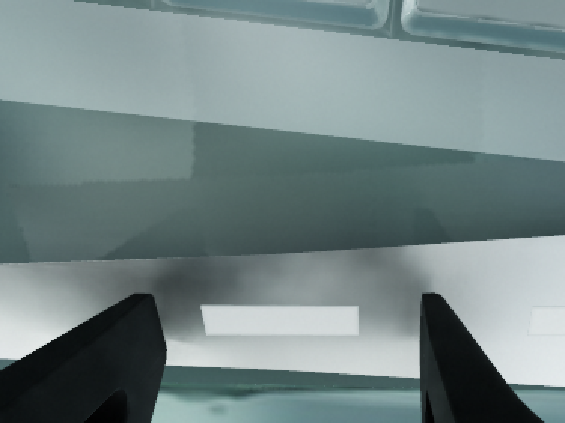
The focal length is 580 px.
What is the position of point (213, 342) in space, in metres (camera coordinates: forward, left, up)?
(0.107, 0.011, -0.023)

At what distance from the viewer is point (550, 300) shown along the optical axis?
92mm

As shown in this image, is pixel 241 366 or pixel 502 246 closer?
pixel 502 246

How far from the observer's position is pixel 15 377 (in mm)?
72

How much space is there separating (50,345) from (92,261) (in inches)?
0.88

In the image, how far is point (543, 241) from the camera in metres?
0.086

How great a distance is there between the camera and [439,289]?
9.4cm

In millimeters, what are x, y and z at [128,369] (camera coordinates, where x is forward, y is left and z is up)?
(91, 21, -23)

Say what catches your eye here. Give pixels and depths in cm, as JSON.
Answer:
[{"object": "thin white strip", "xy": [255, 321], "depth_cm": 10.1}]

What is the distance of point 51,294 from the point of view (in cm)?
10.6

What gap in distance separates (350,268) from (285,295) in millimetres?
12

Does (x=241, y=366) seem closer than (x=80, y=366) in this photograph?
No

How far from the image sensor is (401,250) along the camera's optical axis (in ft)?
0.298

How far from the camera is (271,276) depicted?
9.7cm

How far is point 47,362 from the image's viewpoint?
0.248ft
